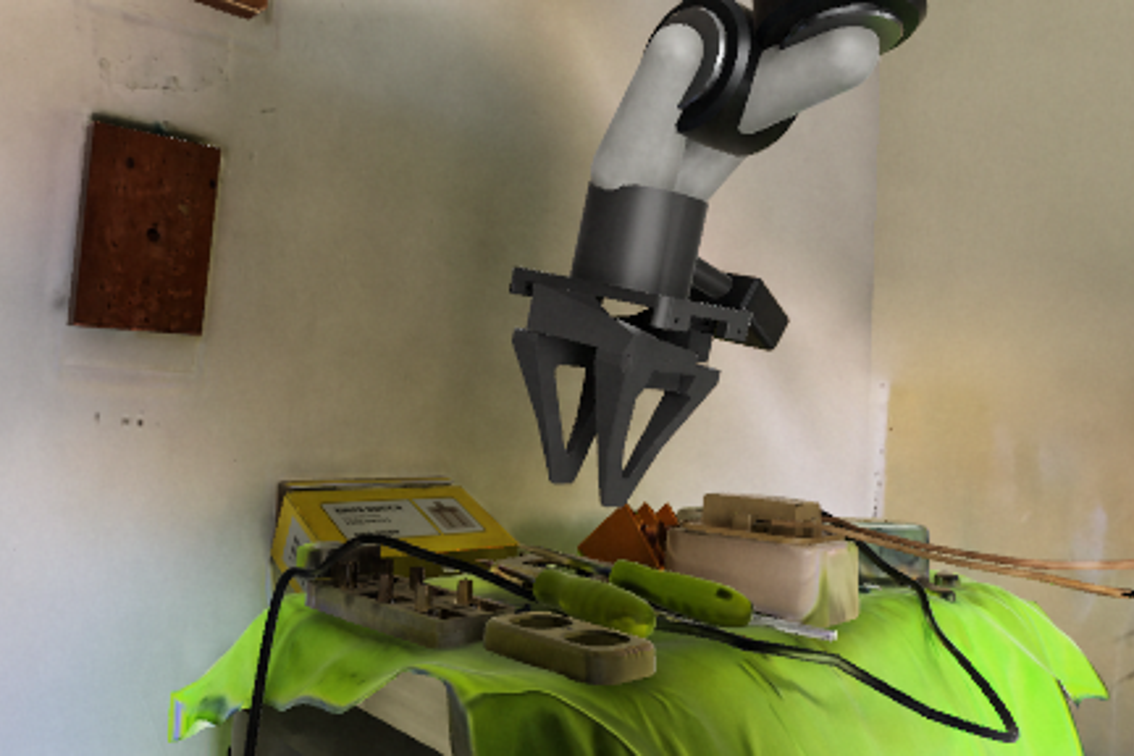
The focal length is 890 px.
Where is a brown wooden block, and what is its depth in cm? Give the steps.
Pixel: (143, 206)
Edges: (134, 330), (154, 134)
Size in pixels = √((154 − 134)² + (330 − 134)²) = 197 px
True size ≈ 13.4 cm
Depth = focal length × true size / size in pixels = 890 × 13.4 / 197 = 60.5 cm
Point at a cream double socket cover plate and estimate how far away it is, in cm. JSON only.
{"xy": [610, 652], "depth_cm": 39.5}
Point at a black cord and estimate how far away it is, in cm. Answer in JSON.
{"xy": [660, 626], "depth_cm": 49.9}
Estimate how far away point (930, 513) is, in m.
1.18
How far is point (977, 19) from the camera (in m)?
1.17
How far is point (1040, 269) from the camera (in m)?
1.10
